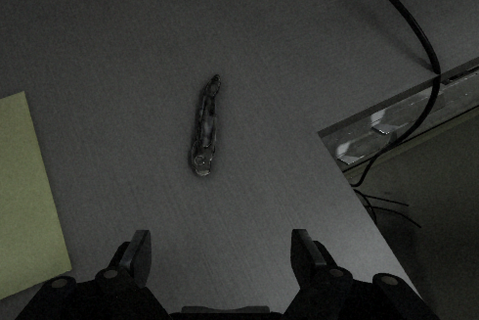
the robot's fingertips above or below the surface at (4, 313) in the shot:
above
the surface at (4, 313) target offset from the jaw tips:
20 centimeters to the left / 13 centimeters down / 10 centimeters forward
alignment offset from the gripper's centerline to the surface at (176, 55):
5 centimeters to the left / 11 centimeters up
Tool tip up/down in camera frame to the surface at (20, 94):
up
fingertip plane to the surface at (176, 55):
26 centimeters
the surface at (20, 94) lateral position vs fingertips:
23 centimeters to the left
